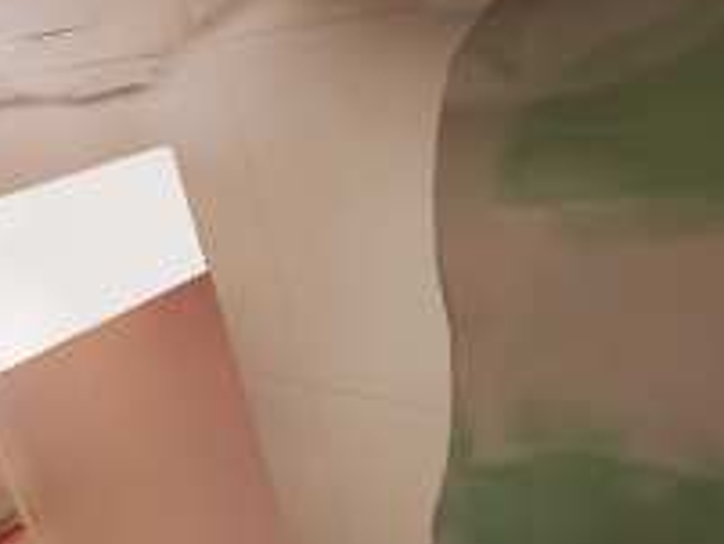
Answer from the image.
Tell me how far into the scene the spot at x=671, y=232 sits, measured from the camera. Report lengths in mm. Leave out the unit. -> 81
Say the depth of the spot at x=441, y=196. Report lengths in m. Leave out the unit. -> 0.090
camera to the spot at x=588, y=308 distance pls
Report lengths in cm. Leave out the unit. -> 8.7
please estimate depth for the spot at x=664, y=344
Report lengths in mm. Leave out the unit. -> 85
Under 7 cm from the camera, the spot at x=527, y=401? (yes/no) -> No
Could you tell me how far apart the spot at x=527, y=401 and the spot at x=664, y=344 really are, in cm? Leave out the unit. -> 1.8
